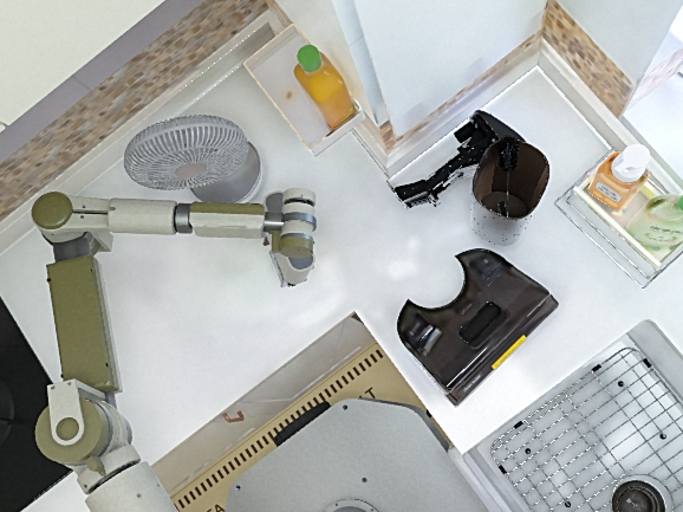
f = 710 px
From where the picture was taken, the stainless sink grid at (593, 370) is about 5 feet away.
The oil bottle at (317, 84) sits 4 feet from the camera.
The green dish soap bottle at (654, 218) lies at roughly 4 feet from the camera.
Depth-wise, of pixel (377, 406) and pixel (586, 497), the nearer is pixel (586, 497).
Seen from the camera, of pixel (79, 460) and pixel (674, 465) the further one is pixel (674, 465).
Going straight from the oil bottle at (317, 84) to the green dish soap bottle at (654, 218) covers 2 feet.
